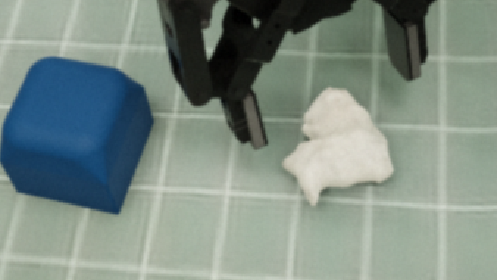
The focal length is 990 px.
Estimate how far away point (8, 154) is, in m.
0.53
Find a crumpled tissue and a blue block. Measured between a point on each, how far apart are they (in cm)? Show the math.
Crumpled tissue: at (335, 121), depth ~ 54.4 cm
Blue block: at (75, 137), depth ~ 51.2 cm
Offset in the image plane ~ 13.9 cm
Depth offset = 54.4 - 51.2 = 3.2 cm
Straight-line distance = sqrt(offset in the image plane**2 + depth offset**2) = sqrt(13.9**2 + 3.2**2) = 14.3 cm
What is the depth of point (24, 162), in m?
0.53
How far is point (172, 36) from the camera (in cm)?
44.2
